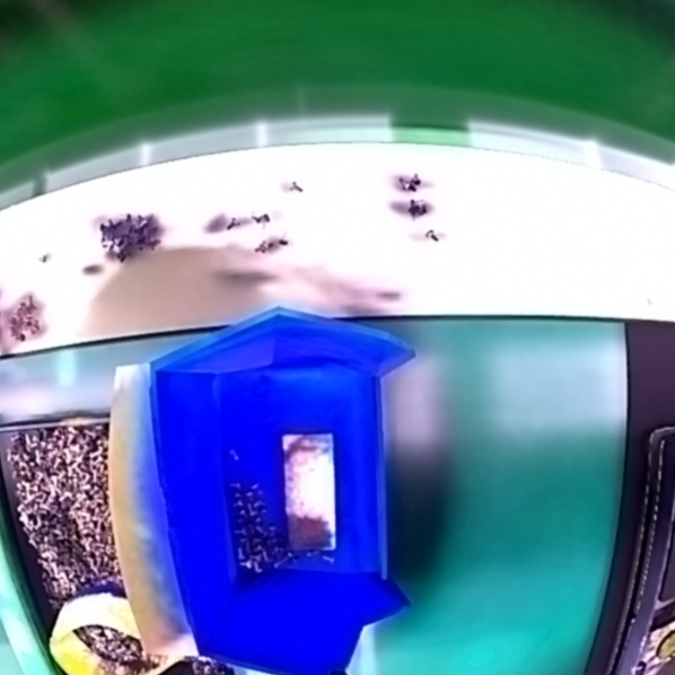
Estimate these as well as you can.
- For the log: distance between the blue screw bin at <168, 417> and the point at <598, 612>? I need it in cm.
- 23.6 cm
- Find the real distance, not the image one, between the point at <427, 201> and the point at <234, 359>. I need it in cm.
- 9.7 cm
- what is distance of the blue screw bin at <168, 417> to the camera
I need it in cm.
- 10.9 cm
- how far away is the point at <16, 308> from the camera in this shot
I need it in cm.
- 14.8 cm
